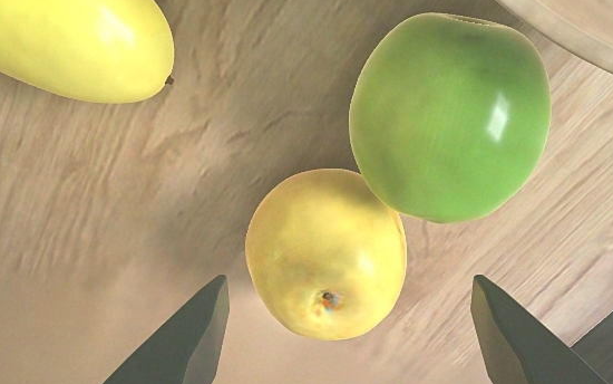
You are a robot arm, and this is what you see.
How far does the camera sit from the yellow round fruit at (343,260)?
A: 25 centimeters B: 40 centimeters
A
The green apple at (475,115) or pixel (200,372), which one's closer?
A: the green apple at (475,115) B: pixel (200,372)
B
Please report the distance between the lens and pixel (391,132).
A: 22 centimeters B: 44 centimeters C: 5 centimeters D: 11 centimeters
A
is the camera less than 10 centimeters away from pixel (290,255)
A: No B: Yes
A
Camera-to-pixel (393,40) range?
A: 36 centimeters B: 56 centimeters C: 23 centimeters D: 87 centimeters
C
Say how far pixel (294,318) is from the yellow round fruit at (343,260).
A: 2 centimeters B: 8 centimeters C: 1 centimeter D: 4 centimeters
D
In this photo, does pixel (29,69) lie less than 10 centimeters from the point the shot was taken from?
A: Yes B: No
B
